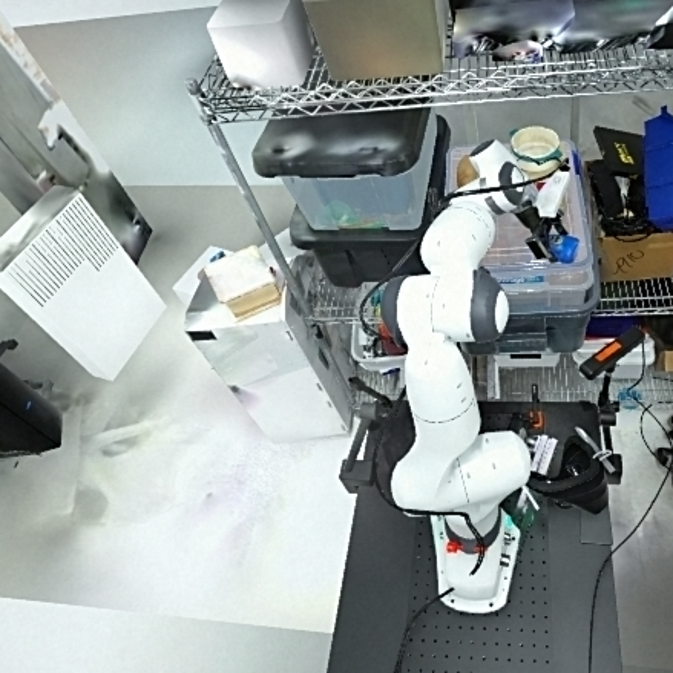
distance camera point 483,488
Answer in feet. Roughly is fine. Reply in plain English. Close to 4 ft.
Report the depth value at point 479,489. Answer in feet. Roughly is fine. Reply in plain English. That's 4 ft.
What's the length of the vector from the blue bin @ 669,196 to point 207,620? Answer in feet. Roughly is fine. Reply in plain English. About 6 ft.
